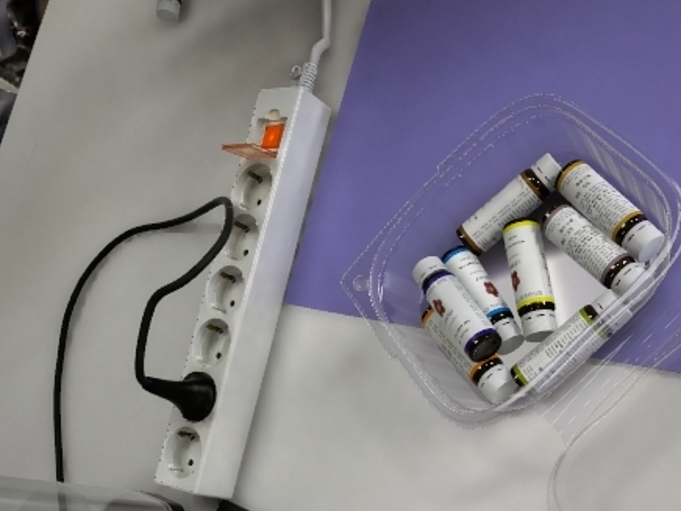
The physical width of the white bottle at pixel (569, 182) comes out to 2.3cm.
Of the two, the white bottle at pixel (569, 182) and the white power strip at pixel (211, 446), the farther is the white power strip.
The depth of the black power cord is 56.0cm.
